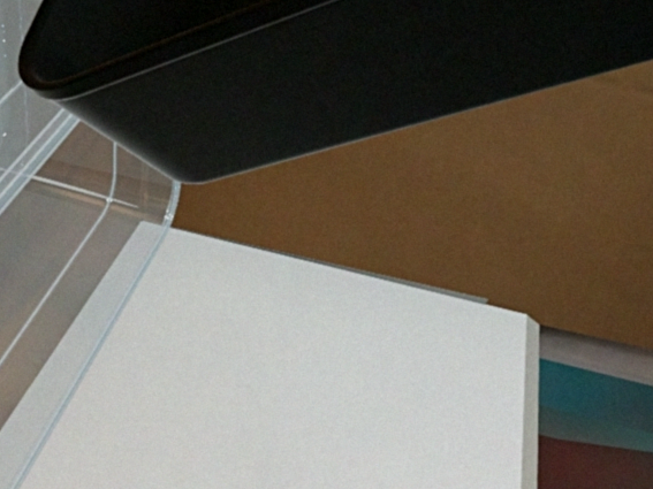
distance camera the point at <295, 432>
25.7 in
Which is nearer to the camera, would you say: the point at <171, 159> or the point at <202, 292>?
the point at <171, 159>
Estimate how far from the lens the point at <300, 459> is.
25.0 in
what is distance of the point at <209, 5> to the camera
10.3 in
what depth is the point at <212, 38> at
6.7 in
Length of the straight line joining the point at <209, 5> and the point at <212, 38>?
3.8 in
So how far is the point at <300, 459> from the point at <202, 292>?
7.3 in
